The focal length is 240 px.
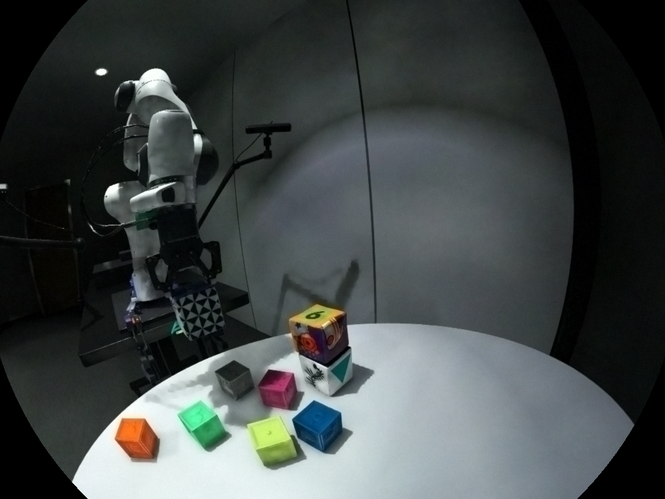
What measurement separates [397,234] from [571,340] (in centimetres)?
105.0

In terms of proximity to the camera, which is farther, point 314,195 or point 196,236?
point 314,195

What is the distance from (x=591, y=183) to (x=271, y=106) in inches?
74.04

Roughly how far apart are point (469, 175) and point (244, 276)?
183.4 centimetres

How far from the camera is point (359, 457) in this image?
26.2 centimetres

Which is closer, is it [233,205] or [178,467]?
[178,467]

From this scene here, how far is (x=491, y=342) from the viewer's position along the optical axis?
488mm

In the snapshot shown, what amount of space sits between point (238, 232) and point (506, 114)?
1990 mm

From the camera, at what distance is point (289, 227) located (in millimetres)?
1538

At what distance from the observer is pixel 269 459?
24.7cm

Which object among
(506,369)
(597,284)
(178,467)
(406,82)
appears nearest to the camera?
(178,467)

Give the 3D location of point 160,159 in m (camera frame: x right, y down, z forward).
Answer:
(-0.272, -0.142, 0.293)

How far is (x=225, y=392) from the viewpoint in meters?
0.404

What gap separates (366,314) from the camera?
1.321 m

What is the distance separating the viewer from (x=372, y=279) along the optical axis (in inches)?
49.42

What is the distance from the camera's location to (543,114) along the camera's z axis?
1.973 ft

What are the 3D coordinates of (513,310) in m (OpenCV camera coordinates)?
(0.810, 0.275, 0.843)
